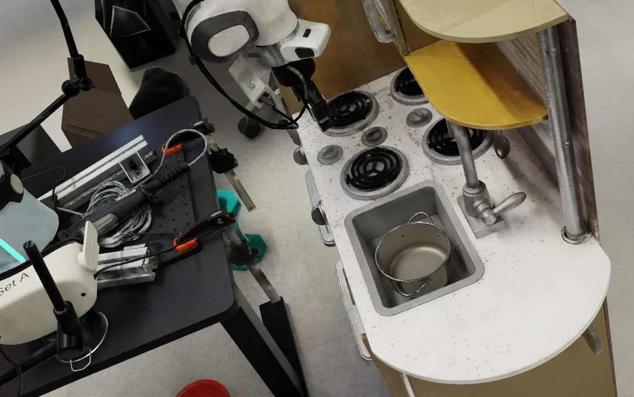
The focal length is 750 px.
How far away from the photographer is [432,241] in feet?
4.348

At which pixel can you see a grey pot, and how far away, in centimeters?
(408, 263), 132.9 centimeters

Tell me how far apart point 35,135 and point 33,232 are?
1498 millimetres

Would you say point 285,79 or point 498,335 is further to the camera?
point 285,79

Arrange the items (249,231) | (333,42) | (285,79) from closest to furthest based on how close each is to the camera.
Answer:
(285,79) < (333,42) < (249,231)

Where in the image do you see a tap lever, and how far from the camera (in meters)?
(485, 207), 1.200 meters

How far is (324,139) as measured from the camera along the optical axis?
5.050 feet

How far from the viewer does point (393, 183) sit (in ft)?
4.490

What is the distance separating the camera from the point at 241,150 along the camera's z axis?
256.4cm

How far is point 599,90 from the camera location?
218.7cm

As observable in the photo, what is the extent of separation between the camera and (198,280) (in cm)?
118.1

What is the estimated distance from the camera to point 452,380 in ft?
3.522

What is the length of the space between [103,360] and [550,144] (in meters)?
0.737

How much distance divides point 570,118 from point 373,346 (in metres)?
0.445

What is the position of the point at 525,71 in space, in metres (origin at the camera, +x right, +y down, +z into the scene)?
(0.295, -0.179, 1.059)

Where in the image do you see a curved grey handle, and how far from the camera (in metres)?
(374, 20), 1.195 metres

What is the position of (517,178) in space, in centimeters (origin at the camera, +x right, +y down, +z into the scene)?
(34.6, -3.4, 129.1)

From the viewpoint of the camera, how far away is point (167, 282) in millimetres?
1201

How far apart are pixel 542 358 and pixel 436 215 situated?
39.9 cm

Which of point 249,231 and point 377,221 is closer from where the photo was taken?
point 377,221

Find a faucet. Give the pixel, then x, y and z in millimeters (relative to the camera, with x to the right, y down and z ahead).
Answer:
(455, 133), at (213, -100, 1152)

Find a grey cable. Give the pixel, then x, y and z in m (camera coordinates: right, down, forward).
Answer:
[109, 191], at (-0.379, -0.012, 1.366)
